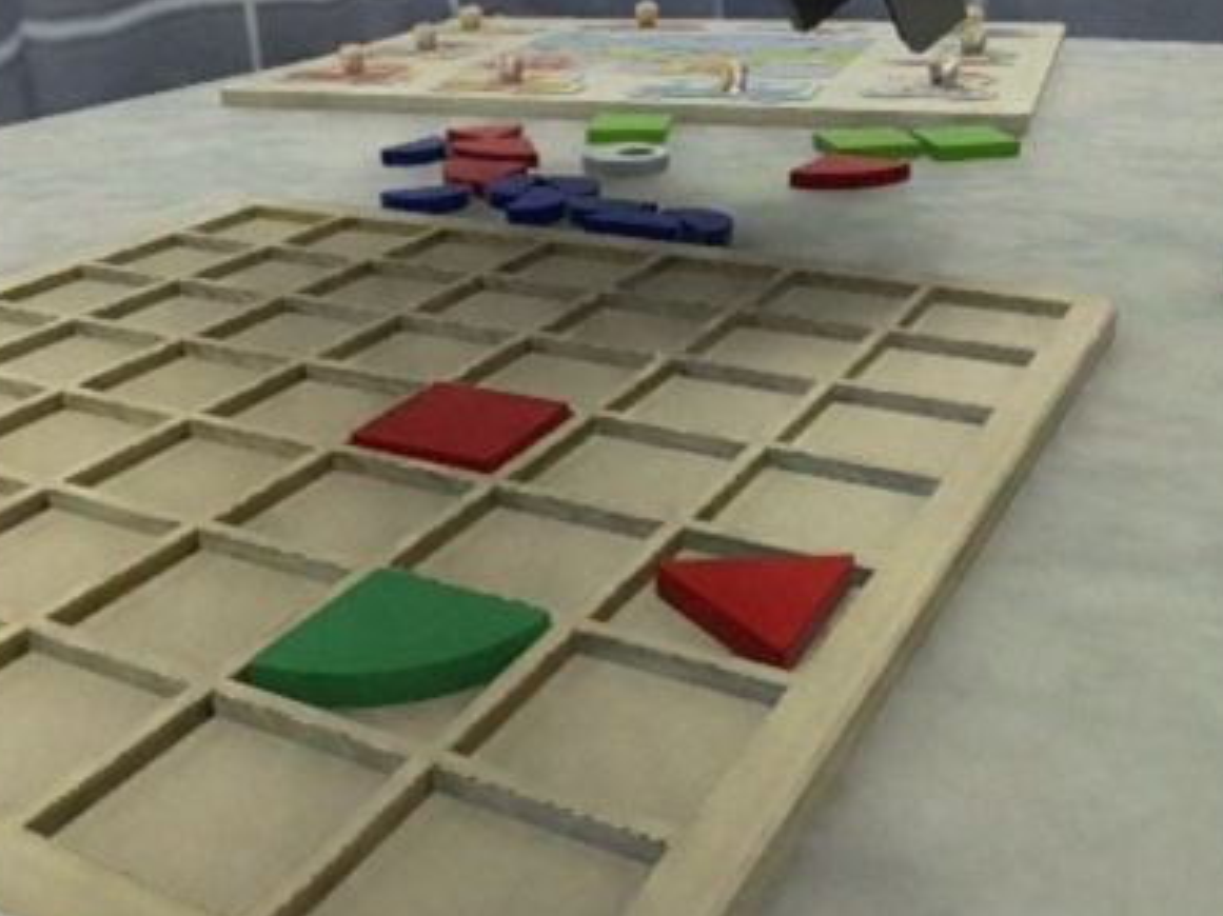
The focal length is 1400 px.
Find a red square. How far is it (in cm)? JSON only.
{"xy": [519, 421], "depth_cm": 21.4}
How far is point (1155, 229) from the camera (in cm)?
33.3
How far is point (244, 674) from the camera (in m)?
0.156
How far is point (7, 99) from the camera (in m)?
0.526
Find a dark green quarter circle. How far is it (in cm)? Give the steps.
Pixel: (469, 636)
Endpoints: (281, 638), (543, 638)
Size in pixels = 543 - 281 = 262 px
True size ≈ 3.0 cm
Distance = focal length × true size / size in pixels = 1400 × 3.0 / 262 = 16.0 cm
